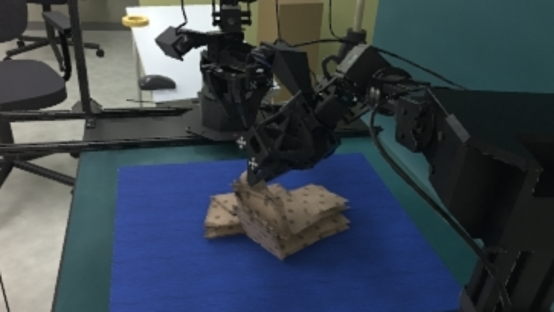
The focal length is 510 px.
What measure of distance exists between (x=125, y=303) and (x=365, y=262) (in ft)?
1.09

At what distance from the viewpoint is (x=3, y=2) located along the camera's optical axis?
2.19m

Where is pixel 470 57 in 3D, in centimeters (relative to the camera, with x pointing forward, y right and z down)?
(93.8, 36.1, -18.3)

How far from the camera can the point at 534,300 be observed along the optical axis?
0.27 metres

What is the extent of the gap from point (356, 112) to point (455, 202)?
369 mm

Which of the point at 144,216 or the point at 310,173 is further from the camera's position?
the point at 310,173

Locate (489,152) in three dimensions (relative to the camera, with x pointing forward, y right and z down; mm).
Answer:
(222, 94, -2)

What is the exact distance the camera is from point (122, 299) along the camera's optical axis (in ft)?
2.14

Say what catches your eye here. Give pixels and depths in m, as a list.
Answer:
- mouse [161,83]: 1.497 m
- spotted cloth [267,216]: 0.707 m

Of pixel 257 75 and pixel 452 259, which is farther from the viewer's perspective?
pixel 452 259

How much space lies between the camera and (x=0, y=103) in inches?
75.42

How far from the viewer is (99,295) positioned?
0.78m

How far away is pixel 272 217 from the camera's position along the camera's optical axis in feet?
2.29

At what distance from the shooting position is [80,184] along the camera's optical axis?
3.392 feet

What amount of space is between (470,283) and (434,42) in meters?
0.87

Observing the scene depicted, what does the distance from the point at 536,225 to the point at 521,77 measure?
0.66 metres

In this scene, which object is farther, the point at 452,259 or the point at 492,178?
the point at 452,259

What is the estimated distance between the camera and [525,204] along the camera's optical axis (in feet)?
0.74
